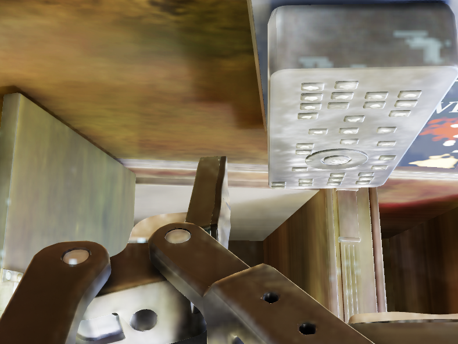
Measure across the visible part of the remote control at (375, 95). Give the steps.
Real size ≈ 5.8 cm
Edges: (267, 97), (446, 94)
Size in pixels = √((446 − 267)² + (97 − 94)²) = 179 px
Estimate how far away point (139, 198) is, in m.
0.497
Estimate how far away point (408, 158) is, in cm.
33.9
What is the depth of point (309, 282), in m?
0.508
